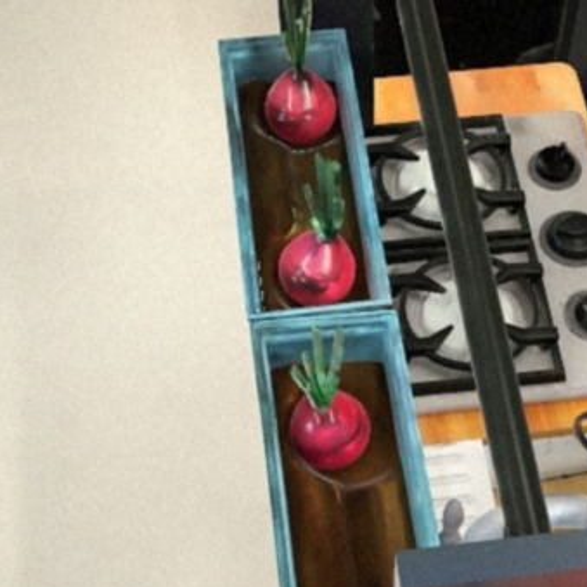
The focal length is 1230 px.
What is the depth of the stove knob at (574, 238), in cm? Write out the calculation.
Real span ≈ 4.1 cm
Edges: (574, 211), (574, 259)
Span in the image = 259 - 211 = 48 px
Depth = focal length * real span / span in the image = 1230 * 4.1 / 48 = 105.1 cm
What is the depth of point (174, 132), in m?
1.867
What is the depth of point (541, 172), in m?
1.086
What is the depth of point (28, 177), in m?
1.824
